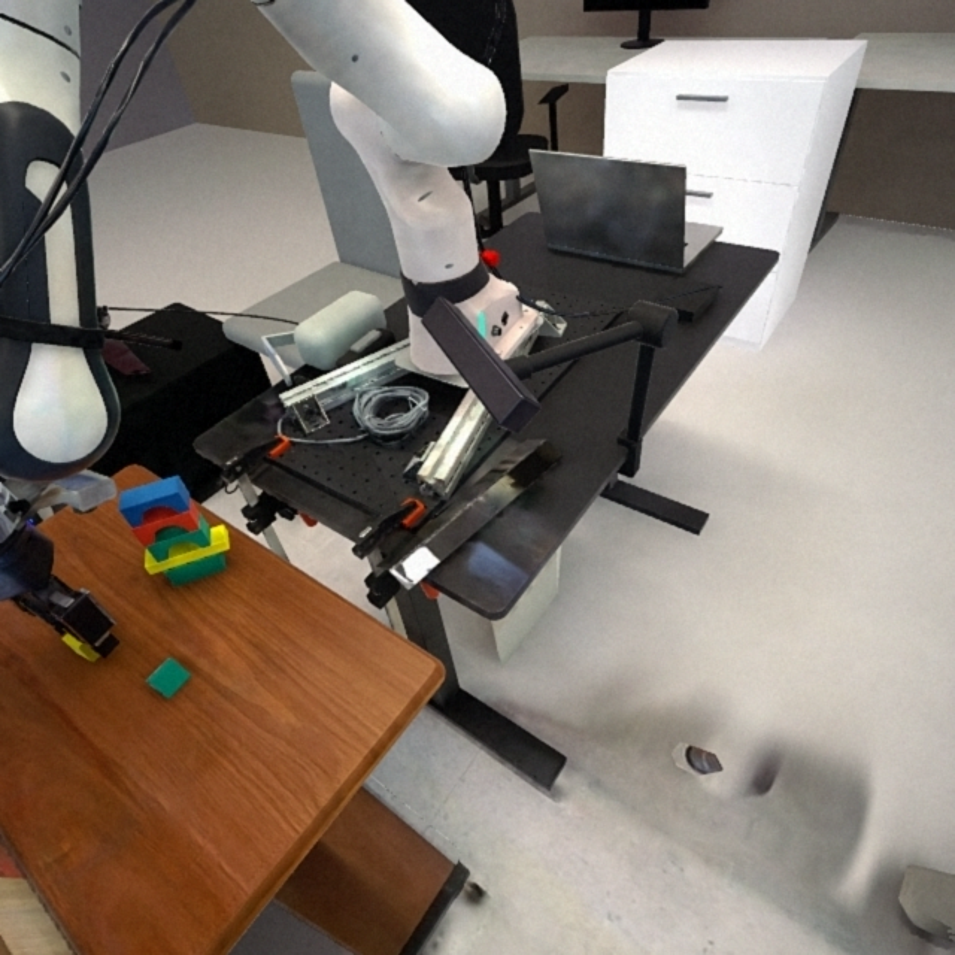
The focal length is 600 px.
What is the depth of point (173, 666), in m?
0.612
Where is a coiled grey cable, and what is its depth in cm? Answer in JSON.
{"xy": [400, 426], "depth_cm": 85.8}
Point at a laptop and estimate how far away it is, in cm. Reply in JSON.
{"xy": [615, 211], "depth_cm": 114.2}
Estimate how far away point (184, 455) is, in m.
1.792
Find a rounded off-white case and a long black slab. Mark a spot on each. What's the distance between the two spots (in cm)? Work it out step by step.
Rounded off-white case: at (366, 314), depth ≈ 106.1 cm
Long black slab: at (426, 552), depth ≈ 72.2 cm
Gap across the image ≈ 40.3 cm
Depth gap = 106.1 - 72.2 = 33.9 cm
Total distance = sqrt(gap across the image^2 + depth gap^2) = sqrt(40.3^2 + 33.9^2) = 52.7 cm
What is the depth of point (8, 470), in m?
0.432
